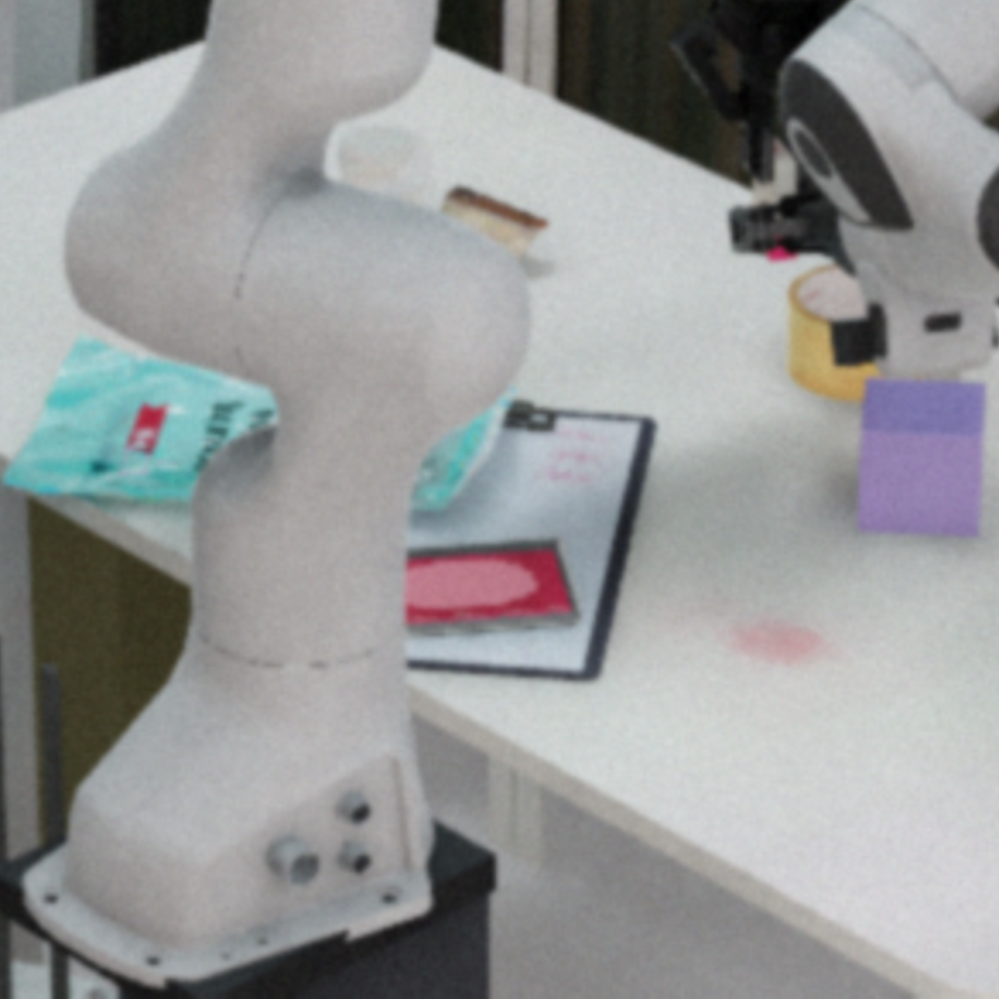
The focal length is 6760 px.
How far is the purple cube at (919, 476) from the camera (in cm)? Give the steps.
Actual span ≈ 9.0 cm
Edges: (917, 533), (924, 380)
Apparent span = sqrt((924 - 917)^2 + (533 - 380)^2) = 153 px
Depth = focal length * actual span / apparent span = 6760 * 9.0 / 153 = 397.6 cm
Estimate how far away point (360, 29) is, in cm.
331.2
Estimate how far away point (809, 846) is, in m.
3.591
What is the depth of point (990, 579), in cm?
384.4
